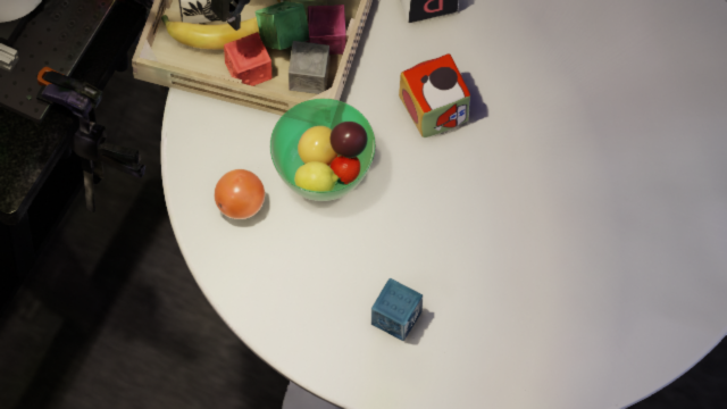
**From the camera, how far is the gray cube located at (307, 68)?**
about 4.13 meters

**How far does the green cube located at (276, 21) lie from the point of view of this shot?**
about 4.14 meters

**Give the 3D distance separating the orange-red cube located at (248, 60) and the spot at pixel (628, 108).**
about 0.56 meters

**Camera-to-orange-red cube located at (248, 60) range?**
about 4.14 meters

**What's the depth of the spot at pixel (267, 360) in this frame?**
about 3.98 meters

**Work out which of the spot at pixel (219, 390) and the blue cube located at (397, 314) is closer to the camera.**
the blue cube located at (397, 314)

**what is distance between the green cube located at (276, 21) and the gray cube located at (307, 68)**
about 0.08 meters

